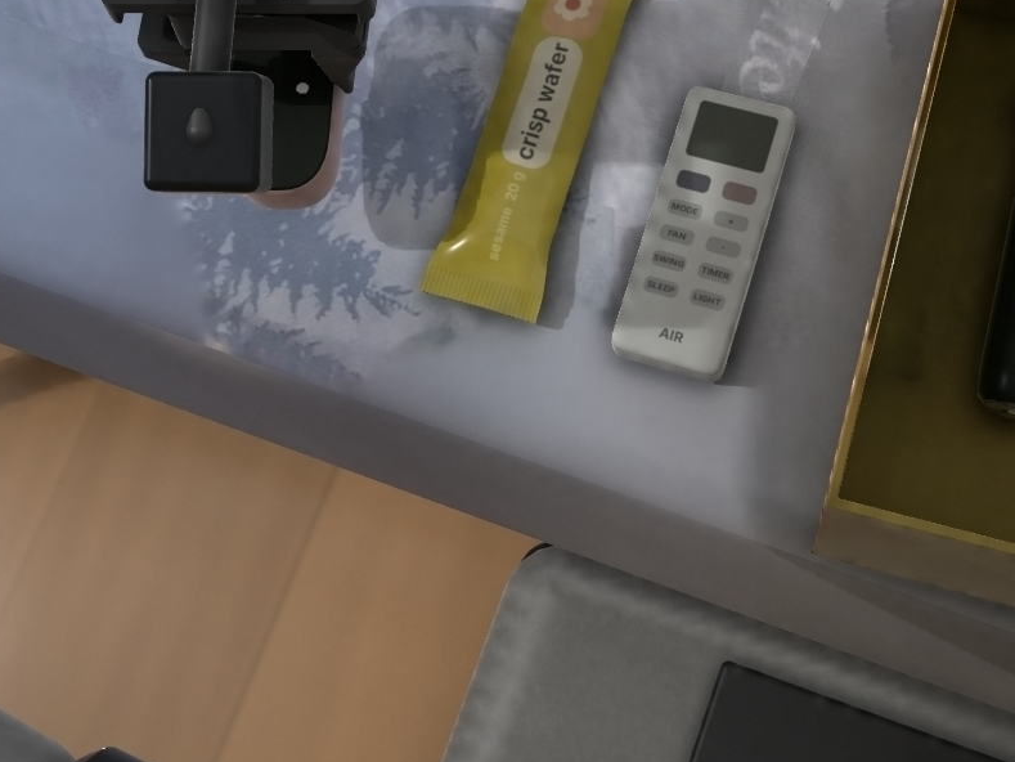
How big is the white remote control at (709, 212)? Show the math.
True size ≈ 12.2 cm
Opposite edges: (663, 369), (744, 96)
Size in the image = √((744 - 663)² + (369 - 96)²) = 285 px
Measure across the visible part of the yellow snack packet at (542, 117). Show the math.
True size ≈ 4.3 cm
Opposite edges: (492, 102), (587, 132)
Size in the image = √((587 - 492)² + (132 - 102)²) = 100 px
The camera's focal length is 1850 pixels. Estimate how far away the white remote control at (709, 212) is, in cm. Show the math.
Distance from the camera = focal length × true size / size in the image = 1850 × 12.2 / 285 = 79.2 cm
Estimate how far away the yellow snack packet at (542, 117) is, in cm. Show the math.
Distance from the camera = focal length × true size / size in the image = 1850 × 4.3 / 100 = 79.5 cm
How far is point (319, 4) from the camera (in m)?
0.669
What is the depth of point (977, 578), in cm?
67.9
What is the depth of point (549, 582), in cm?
108.4
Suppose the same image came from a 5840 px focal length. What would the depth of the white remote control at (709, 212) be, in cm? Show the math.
Distance from the camera = focal length × true size / size in the image = 5840 × 12.2 / 285 = 250.0 cm
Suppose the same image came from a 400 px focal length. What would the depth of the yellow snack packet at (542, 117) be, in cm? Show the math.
Distance from the camera = focal length × true size / size in the image = 400 × 4.3 / 100 = 17.2 cm
